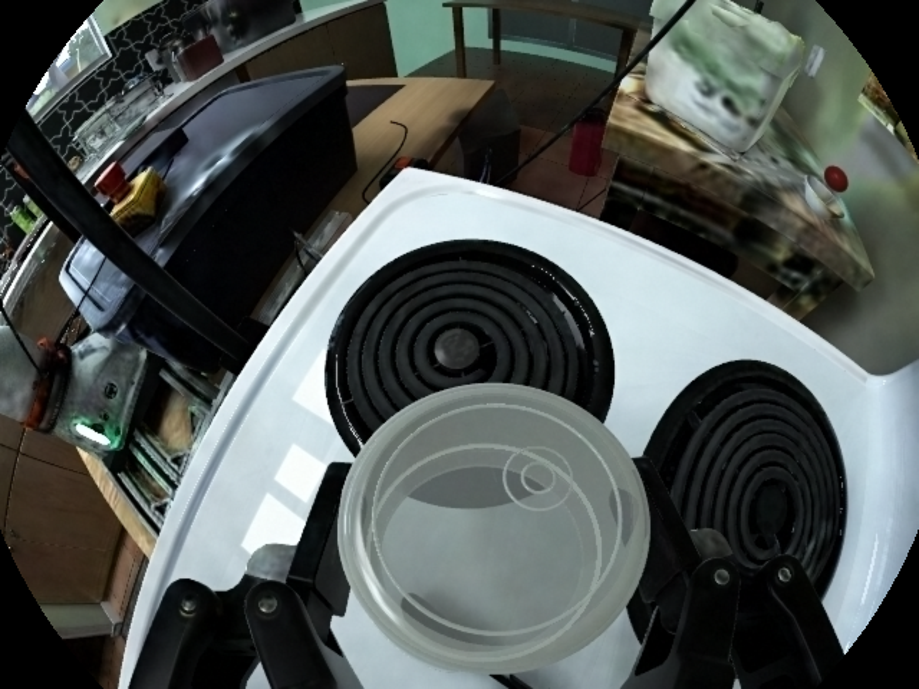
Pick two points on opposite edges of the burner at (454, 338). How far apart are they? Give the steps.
True span ≈ 14.4 cm
Opposite edges: (347, 356), (566, 321)
Apparent span = √((566 - 347)² + (356 - 321)²) = 222 px
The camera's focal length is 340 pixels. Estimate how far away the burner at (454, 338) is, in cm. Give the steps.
Distance from the camera = focal length × true span / apparent span = 340 × 14.4 / 222 = 22.1 cm
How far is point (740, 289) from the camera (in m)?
0.223
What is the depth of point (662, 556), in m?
0.058
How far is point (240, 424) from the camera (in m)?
0.202
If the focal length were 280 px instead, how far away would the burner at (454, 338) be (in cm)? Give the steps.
Distance from the camera = focal length × true span / apparent span = 280 × 14.4 / 222 = 18.2 cm
